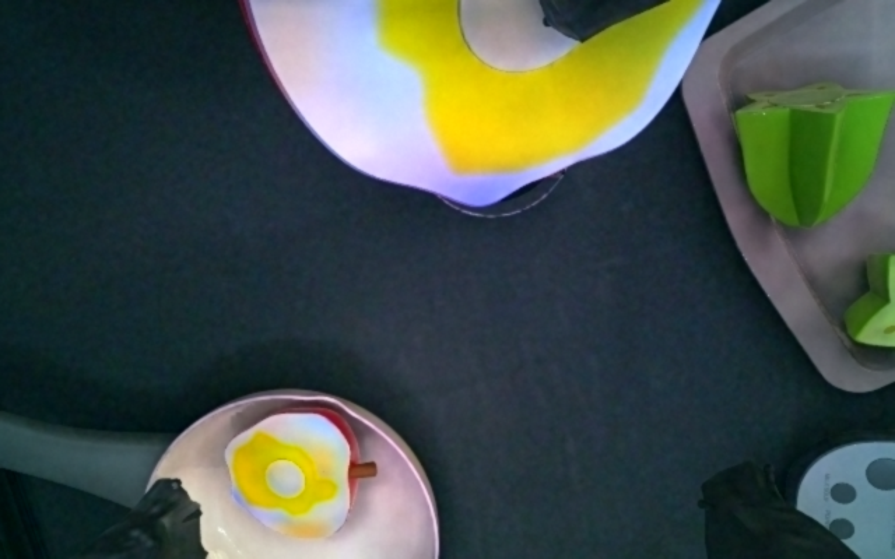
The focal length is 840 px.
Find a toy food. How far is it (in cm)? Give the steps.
Position in the image: (312, 446)
Opposite edges: (254, 424), (348, 517)
Span in the image = sqrt((348 - 254)**2 + (517 - 424)**2) = 132 px
Actual span ~ 5.1 cm
Depth = focal length * actual span / span in the image = 840 * 5.1 / 132 = 32.5 cm
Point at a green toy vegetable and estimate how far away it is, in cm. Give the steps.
Position in the image: (813, 134)
Opposite edges: (744, 165), (879, 146)
Span in the image = sqrt((879 - 744)**2 + (165 - 146)**2) = 136 px
Actual span ~ 4.4 cm
Depth = focal length * actual span / span in the image = 840 * 4.4 / 136 = 27.2 cm
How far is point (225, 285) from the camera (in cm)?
33.7
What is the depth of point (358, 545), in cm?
35.6
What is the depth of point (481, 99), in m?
0.084
